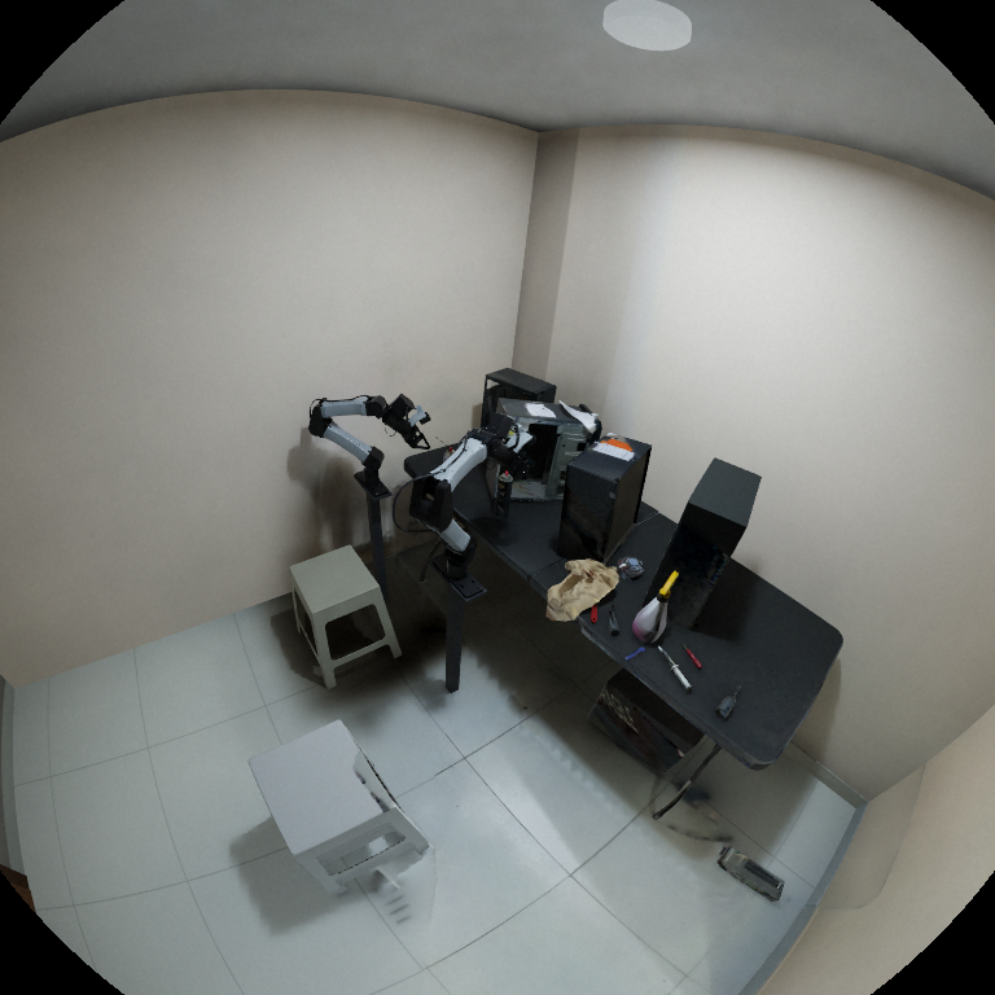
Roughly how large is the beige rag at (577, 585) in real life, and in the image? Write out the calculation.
Actual size ≈ 22.7 cm
Edges: (546, 609), (605, 565)
Size in pixels = sqrt((605 - 546)^2 + (609 - 565)^2) = 74 px
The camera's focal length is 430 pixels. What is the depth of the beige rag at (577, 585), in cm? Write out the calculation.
Depth = focal length * actual size / size in pixels = 430 * 22.7 / 74 = 131.9 cm
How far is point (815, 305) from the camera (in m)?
0.996
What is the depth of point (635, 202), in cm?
135.0
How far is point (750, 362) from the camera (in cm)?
124.9
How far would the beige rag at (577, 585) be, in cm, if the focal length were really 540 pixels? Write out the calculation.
Depth = focal length * actual size / size in pixels = 540 * 22.7 / 74 = 165.6 cm
